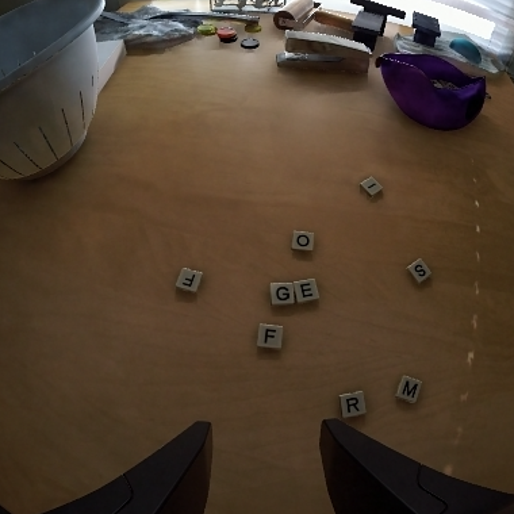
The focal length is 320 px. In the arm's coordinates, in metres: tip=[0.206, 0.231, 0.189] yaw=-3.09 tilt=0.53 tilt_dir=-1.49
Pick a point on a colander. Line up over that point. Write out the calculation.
Colander: at (4, 111)
Going straight down, the gripper lands at: (259, 415)
Error right in the picture ~ -0.210 m
Error up in the picture ~ 0.197 m
Picture right, in the arm's axes = (cos(yaw), sin(yaw)) = (cos(-3.09), sin(-3.09)) = (-0.999, -0.052)
Picture up, in the arm's axes = (-sin(yaw), cos(yaw)) = (0.052, -0.999)
Move = error right * picture right + error up * picture up = -0.210 * (-0.999, -0.052) + 0.197 * (0.052, -0.999) = (0.220, -0.186) m
Target = tip + move = (0.206, 0.231) + (0.220, -0.186) = (0.426, 0.045) m
Distance to move = sqrt(0.220**2 + (-0.186)**2) = 0.288 m
Lined up before moving (within 0.02 m)? 0.288 >= 0.02, so no
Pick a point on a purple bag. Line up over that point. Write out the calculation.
Purple bag: at (434, 112)
Going straight down, the gripper lands at: (259, 415)
Error right in the picture ~ 0.232 m
Error up in the picture ~ 0.312 m
Picture right, in the arm's axes = (cos(yaw), sin(yaw)) = (cos(-3.09), sin(-3.09)) = (-0.999, -0.052)
Picture up, in the arm's axes = (-sin(yaw), cos(yaw)) = (0.052, -0.999)
Move = error right * picture right + error up * picture up = 0.232 * (-0.999, -0.052) + 0.312 * (0.052, -0.999) = (-0.216, -0.324) m
Target = tip + move = (0.206, 0.231) + (-0.216, -0.324) = (-0.010, -0.093) m
Distance to move = sqrt((-0.216)**2 + (-0.324)**2) = 0.389 m
Lined up before moving (within 0.02 m)? 0.389 >= 0.02, so no
